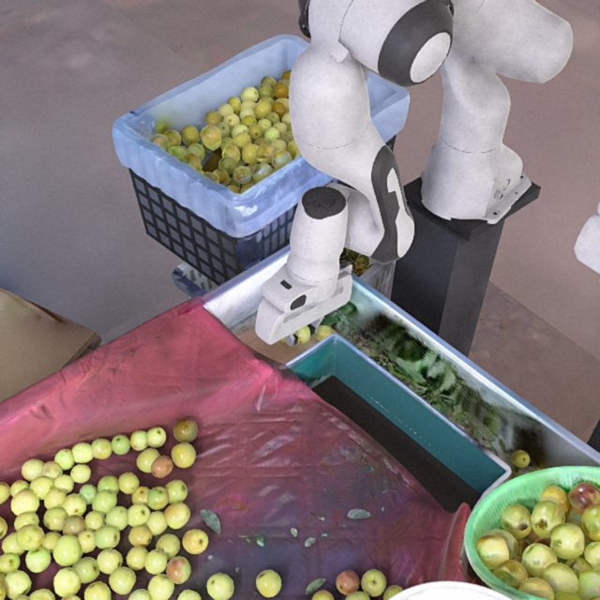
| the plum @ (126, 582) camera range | 1.01 m |
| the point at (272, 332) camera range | 1.22 m |
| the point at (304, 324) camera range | 1.29 m |
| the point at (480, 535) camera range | 1.04 m |
